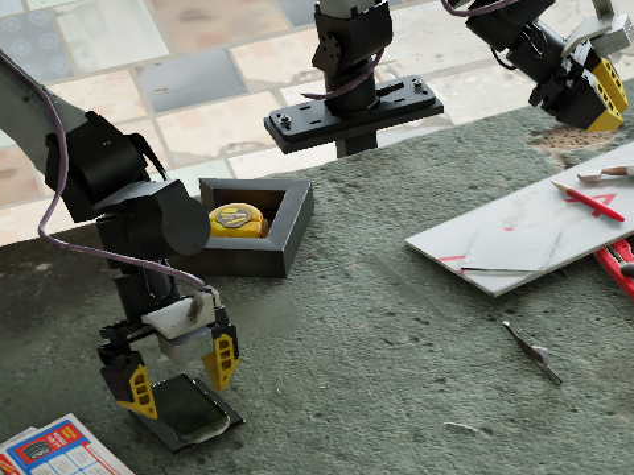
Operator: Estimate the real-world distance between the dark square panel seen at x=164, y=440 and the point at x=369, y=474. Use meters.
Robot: 0.21 meters
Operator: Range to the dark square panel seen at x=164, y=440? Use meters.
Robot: 2.08 meters
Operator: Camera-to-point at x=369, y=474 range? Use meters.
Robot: 2.01 meters
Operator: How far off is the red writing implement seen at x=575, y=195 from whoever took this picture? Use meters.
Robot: 2.36 meters
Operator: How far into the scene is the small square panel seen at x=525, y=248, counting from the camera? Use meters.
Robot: 2.28 meters
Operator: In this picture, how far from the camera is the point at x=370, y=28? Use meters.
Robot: 2.51 meters
